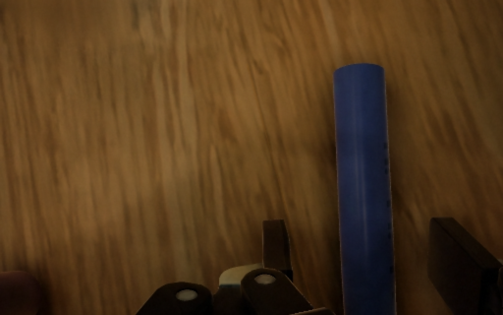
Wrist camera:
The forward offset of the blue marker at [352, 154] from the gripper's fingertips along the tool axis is 0.009 m.
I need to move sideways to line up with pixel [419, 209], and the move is 0.027 m right.
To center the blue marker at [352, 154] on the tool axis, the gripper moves 0.000 m left and 0.029 m up.
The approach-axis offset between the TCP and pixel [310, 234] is 0.014 m.
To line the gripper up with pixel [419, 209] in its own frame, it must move 0.006 m up.
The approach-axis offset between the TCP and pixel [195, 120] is 0.033 m.
